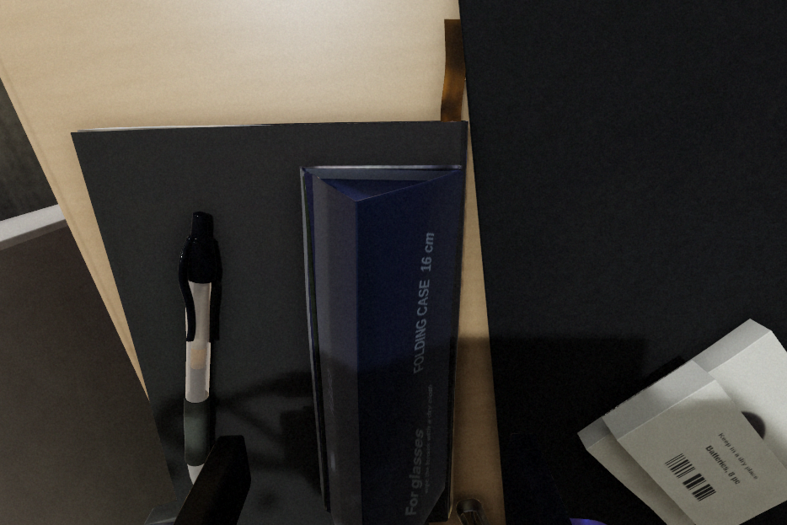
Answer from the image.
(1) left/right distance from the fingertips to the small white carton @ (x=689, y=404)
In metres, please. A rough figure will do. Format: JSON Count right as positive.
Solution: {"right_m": 0.13}
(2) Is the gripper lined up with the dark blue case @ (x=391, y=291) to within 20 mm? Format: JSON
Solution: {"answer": false}
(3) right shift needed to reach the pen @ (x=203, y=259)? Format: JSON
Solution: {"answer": false}
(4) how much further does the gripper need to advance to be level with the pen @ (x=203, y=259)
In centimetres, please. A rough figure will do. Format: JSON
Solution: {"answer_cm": 4}
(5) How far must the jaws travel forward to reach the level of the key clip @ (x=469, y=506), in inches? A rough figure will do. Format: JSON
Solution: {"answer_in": 2}
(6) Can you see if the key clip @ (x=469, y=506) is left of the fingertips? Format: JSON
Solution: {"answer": false}
